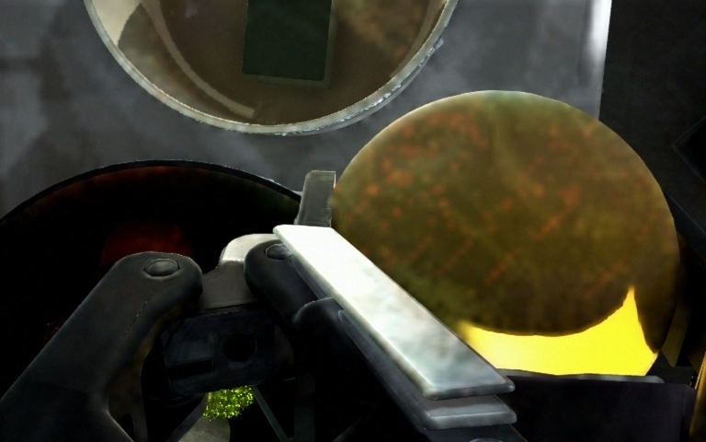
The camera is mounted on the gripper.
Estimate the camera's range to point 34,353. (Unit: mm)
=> 287 mm or so.
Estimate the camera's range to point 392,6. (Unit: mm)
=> 286 mm or so.
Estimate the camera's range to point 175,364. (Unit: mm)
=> 117 mm or so.
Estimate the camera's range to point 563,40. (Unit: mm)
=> 310 mm or so.
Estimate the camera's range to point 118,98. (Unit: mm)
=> 325 mm or so.
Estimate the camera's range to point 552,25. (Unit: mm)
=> 310 mm or so.
